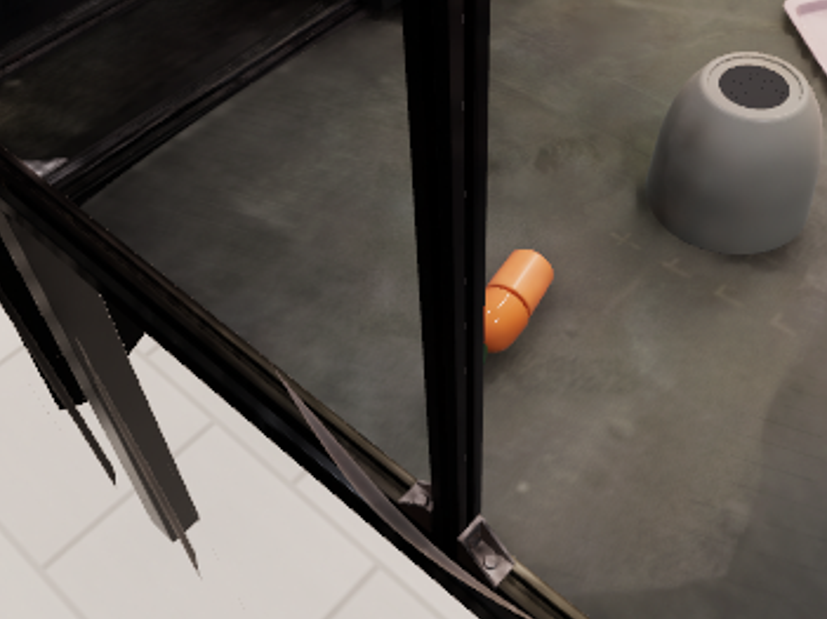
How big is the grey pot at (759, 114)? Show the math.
True size ≈ 14.5 cm
Edges: (713, 251), (763, 54)
Size in pixels = √((763 - 713)² + (251 - 54)²) = 203 px
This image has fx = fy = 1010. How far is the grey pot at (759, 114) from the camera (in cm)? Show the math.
Distance from the camera = focal length × true size / size in pixels = 1010 × 14.5 / 203 = 72.1 cm
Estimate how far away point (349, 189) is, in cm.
79.3
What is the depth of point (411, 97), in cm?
33.2
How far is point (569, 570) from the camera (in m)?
0.58
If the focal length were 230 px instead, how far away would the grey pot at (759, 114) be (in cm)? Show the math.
Distance from the camera = focal length × true size / size in pixels = 230 × 14.5 / 203 = 16.4 cm
